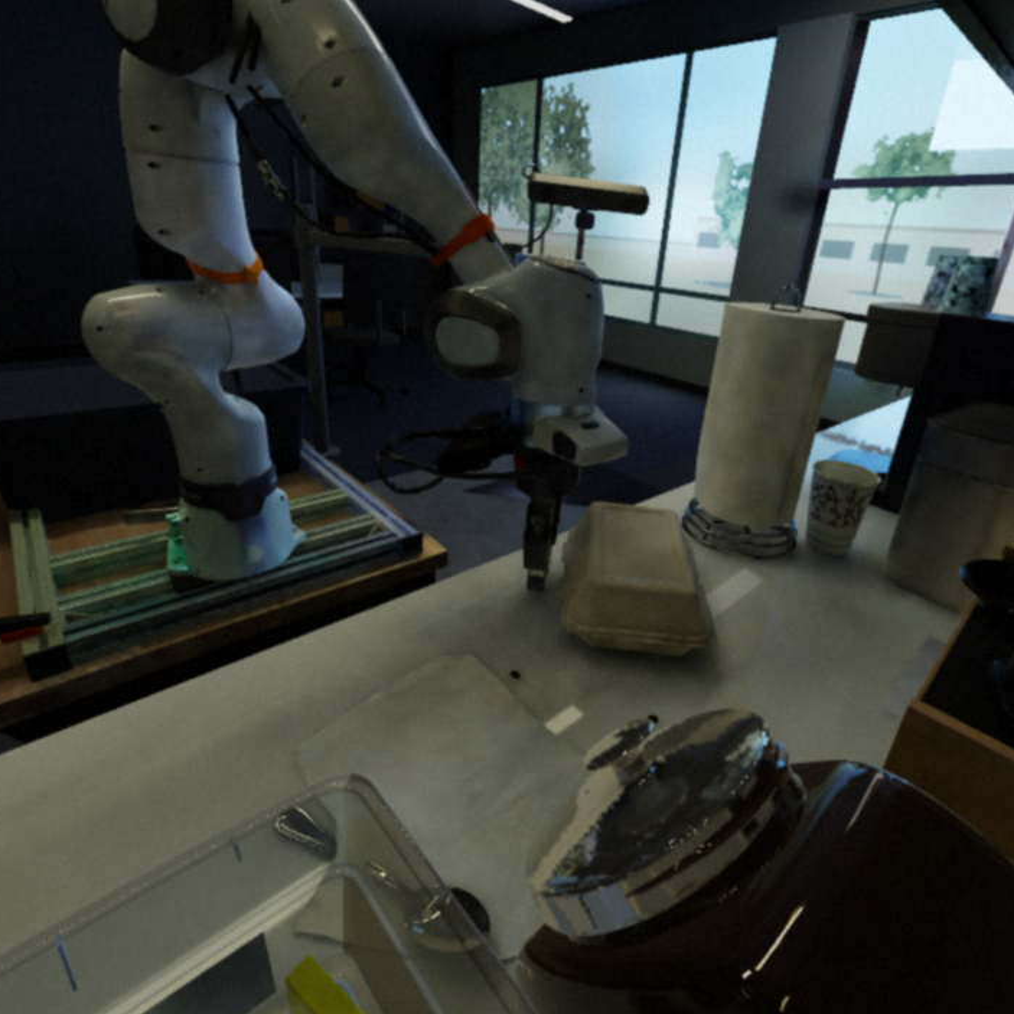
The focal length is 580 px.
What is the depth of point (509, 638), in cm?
59.6
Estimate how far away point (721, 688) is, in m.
0.552
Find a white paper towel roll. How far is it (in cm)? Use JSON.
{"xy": [772, 431], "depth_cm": 72.9}
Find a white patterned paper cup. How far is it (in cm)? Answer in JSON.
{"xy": [832, 511], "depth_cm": 79.5}
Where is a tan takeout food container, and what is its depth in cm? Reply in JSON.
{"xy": [654, 574], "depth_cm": 58.7}
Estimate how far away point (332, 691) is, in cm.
51.0
